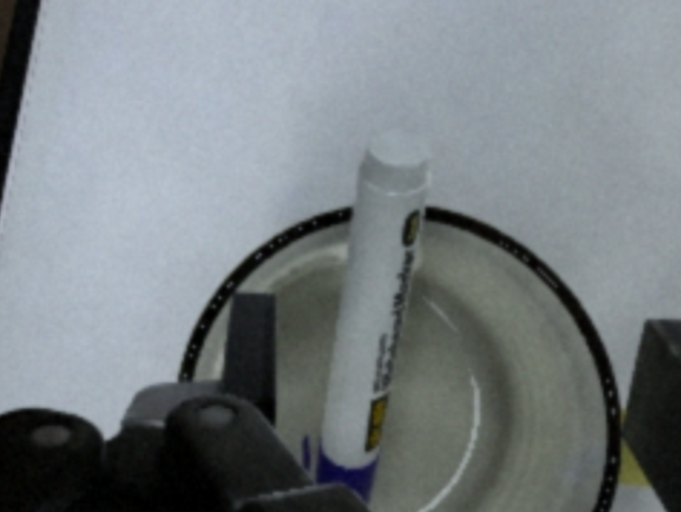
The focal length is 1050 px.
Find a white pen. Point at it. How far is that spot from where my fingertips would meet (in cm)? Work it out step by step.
Where the fingertips would meet: pixel (448, 349), depth ≈ 17.1 cm
White pen: pixel (386, 291), depth ≈ 22.4 cm
Ahead = object depth - fingertip depth = 22.4 - 17.1 = 5.3 cm
Right of the fingertips ≈ -0.2 cm
Down from the fingertips ≈ -0.7 cm
Distance = √(ahead² + right² + down²) = √(5.3² + (-0.2)² + (-0.7)²) = 5.3 cm
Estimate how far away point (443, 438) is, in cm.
30.3
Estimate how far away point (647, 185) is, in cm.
31.7
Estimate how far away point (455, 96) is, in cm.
32.1
